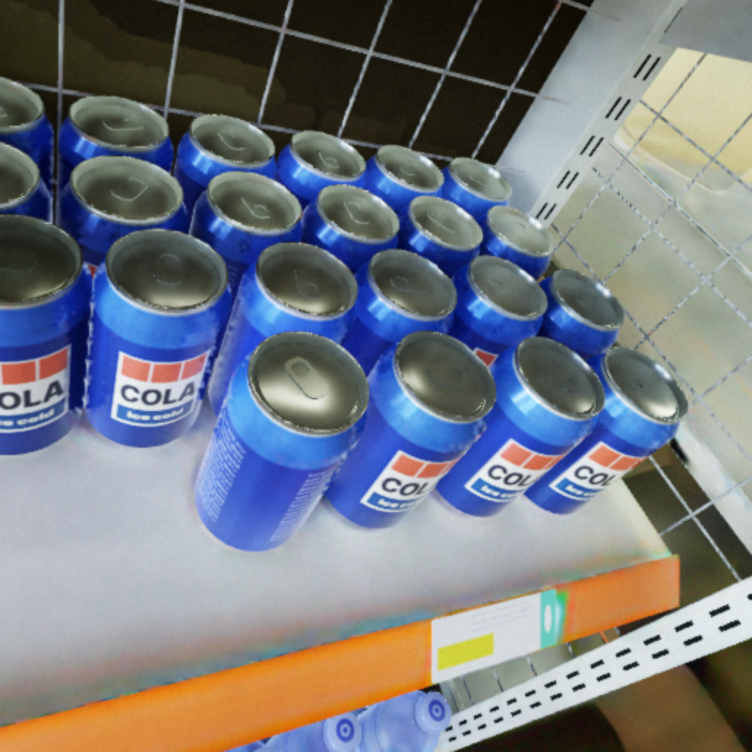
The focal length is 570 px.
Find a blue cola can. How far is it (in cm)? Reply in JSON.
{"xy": [183, 310], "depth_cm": 24.7}
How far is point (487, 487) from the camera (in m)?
0.332
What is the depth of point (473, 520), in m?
0.360
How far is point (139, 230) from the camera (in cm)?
27.2
